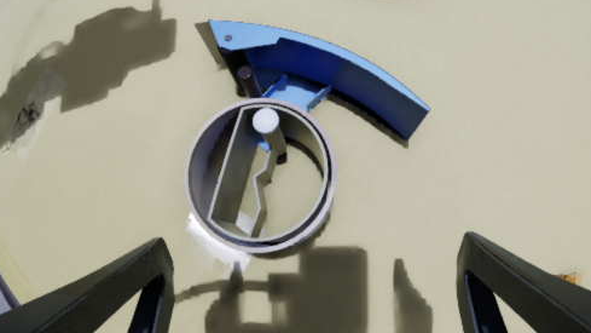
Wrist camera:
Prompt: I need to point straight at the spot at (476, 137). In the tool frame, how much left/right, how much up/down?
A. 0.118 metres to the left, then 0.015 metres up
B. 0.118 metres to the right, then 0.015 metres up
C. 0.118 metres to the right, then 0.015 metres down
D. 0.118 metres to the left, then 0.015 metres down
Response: C

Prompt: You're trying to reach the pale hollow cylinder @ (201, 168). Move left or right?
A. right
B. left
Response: B

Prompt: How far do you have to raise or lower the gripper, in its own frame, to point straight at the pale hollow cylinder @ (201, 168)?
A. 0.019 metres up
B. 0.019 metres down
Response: B

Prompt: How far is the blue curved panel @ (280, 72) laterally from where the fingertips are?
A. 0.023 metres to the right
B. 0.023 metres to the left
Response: B

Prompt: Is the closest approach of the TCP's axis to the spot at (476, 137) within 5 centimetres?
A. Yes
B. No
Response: B

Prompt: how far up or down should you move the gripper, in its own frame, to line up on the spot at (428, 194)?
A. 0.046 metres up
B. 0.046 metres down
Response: B

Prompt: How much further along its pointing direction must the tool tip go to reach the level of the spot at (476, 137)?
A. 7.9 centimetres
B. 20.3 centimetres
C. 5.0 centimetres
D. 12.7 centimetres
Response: D

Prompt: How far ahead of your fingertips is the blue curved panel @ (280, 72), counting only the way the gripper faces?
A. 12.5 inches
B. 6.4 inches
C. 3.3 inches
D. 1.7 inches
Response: B

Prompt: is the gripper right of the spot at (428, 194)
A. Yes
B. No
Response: B

